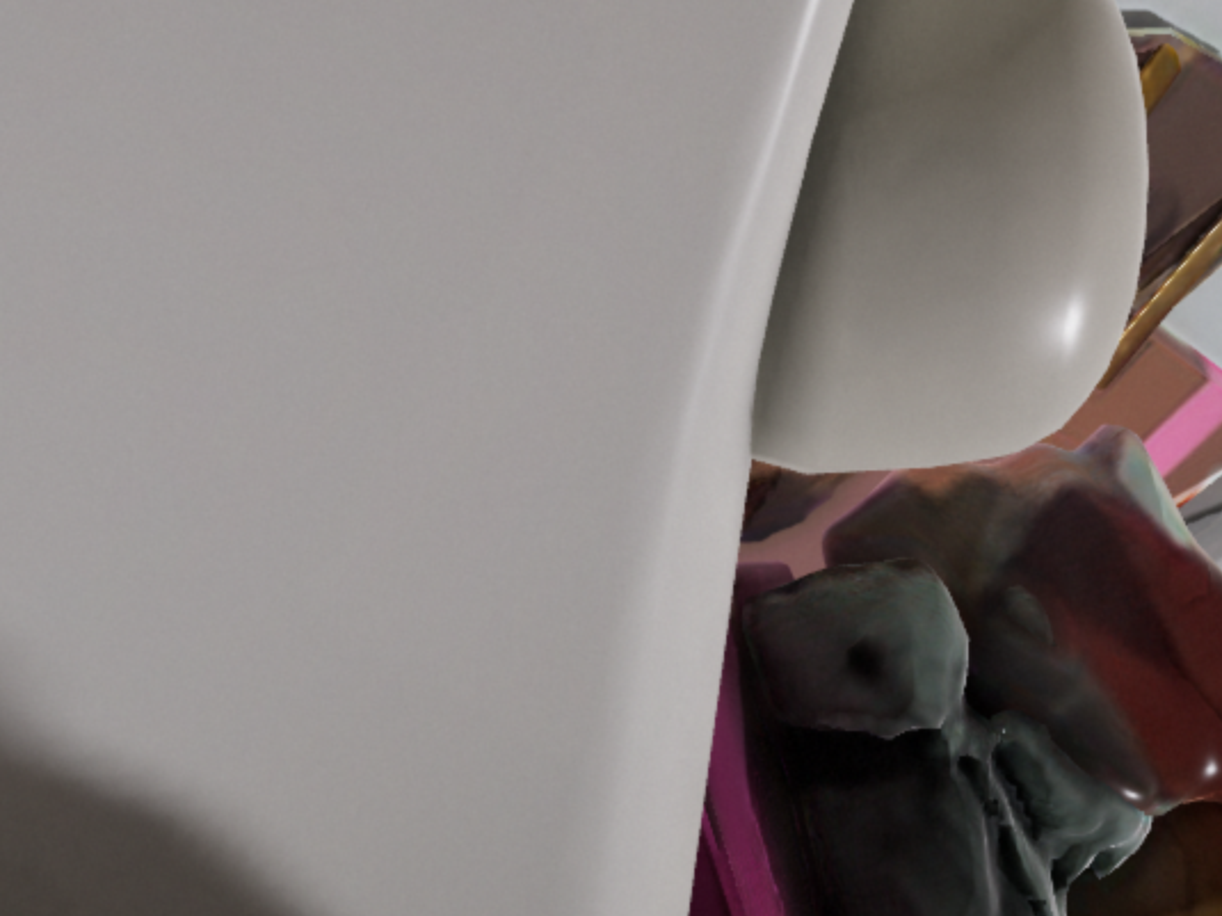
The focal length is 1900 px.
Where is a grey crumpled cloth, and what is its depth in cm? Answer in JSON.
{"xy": [994, 825], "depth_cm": 49.4}
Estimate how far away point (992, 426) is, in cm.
4.2
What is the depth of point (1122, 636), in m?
0.520
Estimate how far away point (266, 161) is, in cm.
3.3
